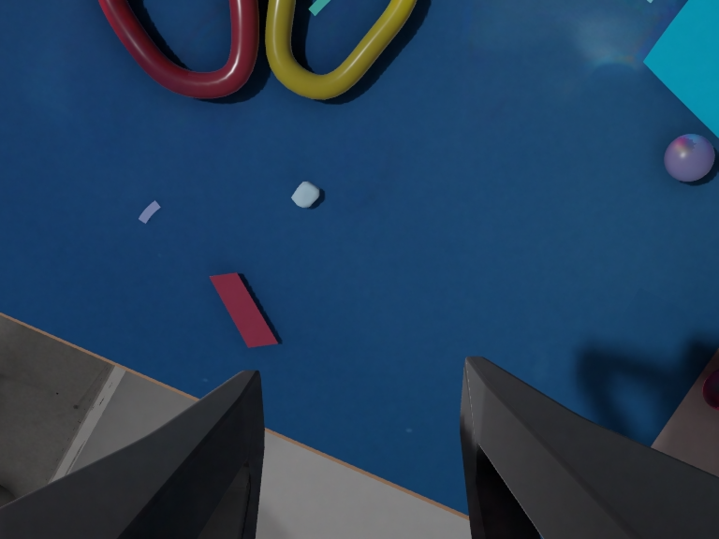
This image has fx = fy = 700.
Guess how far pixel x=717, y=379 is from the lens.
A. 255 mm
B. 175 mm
A
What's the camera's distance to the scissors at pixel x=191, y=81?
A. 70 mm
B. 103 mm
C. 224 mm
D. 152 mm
C
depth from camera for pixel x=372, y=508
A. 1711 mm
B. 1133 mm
B
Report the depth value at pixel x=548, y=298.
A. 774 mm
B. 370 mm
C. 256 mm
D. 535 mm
C
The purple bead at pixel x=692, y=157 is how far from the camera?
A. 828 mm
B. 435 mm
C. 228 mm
C
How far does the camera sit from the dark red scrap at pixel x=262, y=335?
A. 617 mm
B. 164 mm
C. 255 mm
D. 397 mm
C
